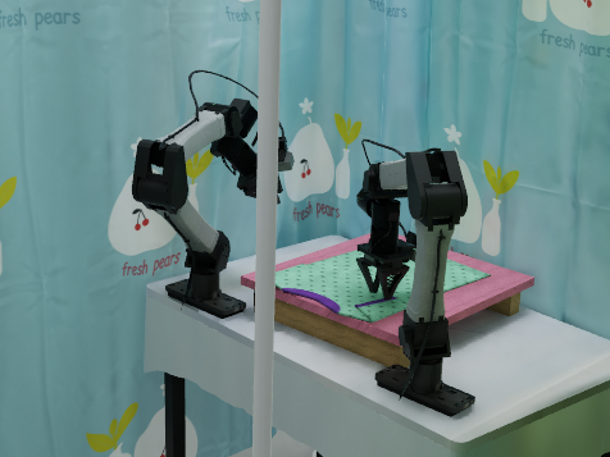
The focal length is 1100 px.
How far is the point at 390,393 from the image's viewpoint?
2.086 meters

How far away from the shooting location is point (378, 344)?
2.201 metres

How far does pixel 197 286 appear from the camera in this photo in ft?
8.010

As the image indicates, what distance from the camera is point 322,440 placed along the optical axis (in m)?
2.188

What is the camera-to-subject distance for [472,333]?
2364mm

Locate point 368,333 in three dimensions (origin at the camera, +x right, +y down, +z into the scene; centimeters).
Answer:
(12.7, 21.0, 218.5)

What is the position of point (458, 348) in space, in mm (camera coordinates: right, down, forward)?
(322, 254, 2287)

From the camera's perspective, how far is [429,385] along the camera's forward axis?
2039 millimetres

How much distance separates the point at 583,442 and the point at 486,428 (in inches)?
12.06

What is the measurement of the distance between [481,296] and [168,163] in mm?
713

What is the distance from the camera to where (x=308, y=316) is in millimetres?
2325

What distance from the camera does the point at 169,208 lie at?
7.290ft

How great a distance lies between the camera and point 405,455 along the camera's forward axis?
2016 mm

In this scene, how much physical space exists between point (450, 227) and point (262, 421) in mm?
734

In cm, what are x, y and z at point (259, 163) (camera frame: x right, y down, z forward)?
(-4.9, -7.2, 123.4)

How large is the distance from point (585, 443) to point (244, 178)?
36.94 inches
